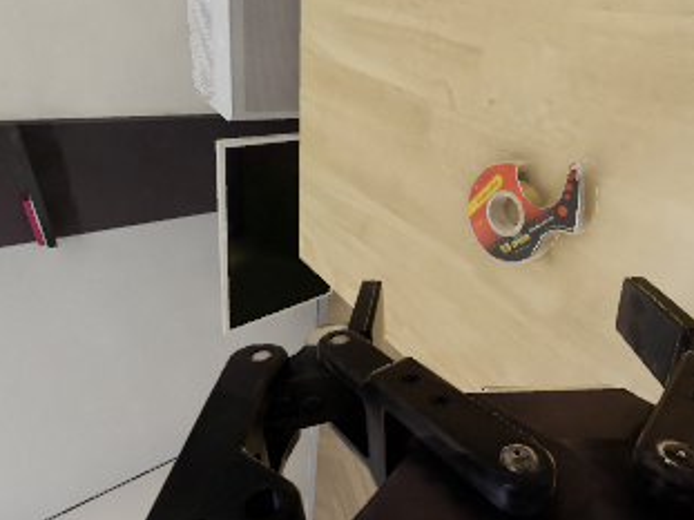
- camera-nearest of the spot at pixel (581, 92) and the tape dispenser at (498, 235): The spot at pixel (581, 92).
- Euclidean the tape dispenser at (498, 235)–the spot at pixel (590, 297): 2.7 inches.
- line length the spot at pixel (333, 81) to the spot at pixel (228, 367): 14.1 inches.
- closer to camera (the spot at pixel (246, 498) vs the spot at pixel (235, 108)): The spot at pixel (246, 498).
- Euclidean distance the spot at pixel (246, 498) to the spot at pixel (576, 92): 9.5 inches.
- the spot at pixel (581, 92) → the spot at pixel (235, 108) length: 40.0 inches.
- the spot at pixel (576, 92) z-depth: 8.5 inches.
